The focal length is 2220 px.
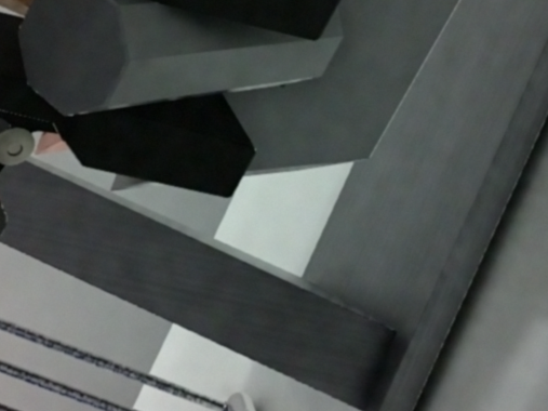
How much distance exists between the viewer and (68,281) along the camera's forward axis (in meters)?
0.628

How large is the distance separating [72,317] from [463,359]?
0.991 ft

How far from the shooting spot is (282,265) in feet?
1.675

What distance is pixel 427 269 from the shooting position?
0.357m

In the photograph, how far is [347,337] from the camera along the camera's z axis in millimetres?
358

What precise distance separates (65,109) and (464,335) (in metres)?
0.141

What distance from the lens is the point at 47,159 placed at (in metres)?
0.622

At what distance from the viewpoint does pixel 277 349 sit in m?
0.359

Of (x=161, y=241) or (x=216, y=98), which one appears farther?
(x=161, y=241)

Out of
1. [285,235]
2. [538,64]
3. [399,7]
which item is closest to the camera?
[399,7]

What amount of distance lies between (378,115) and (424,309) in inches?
2.92

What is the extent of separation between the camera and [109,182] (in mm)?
625

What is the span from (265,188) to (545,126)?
0.756 ft

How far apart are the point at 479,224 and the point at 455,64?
60 mm

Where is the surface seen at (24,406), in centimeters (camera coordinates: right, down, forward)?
(-7.1, 5.7, 63.2)

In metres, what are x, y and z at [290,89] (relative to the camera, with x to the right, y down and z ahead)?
(0.002, -0.014, 0.271)

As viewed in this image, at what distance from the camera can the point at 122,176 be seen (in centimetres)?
32.0

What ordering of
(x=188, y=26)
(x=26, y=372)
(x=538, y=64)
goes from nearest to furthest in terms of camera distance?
(x=188, y=26) < (x=538, y=64) < (x=26, y=372)

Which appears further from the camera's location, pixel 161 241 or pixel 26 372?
pixel 26 372

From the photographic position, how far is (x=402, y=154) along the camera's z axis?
0.411 meters

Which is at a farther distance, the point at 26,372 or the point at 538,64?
the point at 26,372

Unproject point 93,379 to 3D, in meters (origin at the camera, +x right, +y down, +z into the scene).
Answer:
(-0.051, 0.049, 0.633)
